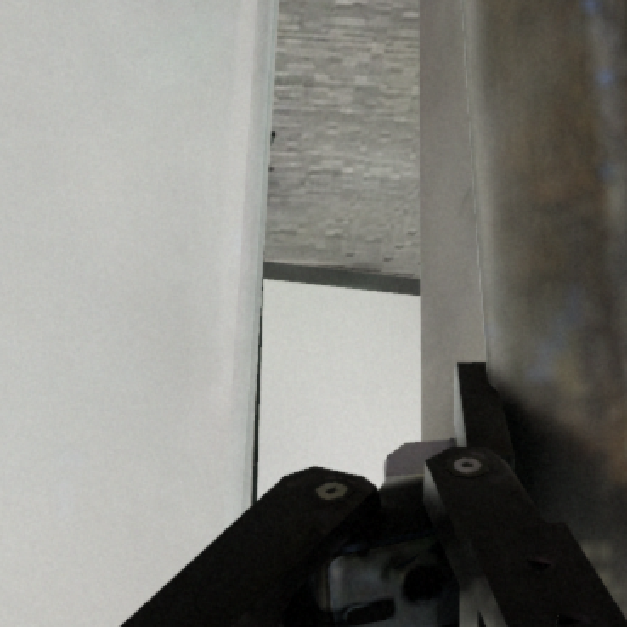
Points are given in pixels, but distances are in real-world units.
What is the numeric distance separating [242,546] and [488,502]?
31 mm

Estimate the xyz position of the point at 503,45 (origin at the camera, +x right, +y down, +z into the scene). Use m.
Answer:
(0.033, -0.047, 0.159)

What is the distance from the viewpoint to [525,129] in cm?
15.2

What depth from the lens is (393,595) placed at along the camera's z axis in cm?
11.9

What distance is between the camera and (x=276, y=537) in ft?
0.355

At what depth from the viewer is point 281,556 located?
0.104m

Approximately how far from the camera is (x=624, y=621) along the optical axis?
3.28 inches

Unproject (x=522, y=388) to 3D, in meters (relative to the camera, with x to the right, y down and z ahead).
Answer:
(0.034, 0.012, 0.146)

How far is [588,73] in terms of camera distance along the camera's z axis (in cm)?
14.4

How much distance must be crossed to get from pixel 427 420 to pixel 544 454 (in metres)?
0.618

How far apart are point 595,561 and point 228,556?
58 millimetres

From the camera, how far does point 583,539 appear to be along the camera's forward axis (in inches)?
5.24

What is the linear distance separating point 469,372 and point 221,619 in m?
0.077

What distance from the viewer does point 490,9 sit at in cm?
16.4

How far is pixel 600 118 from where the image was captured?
141mm

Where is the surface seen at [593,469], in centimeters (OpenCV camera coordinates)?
(4.2, 2.3, 13.3)
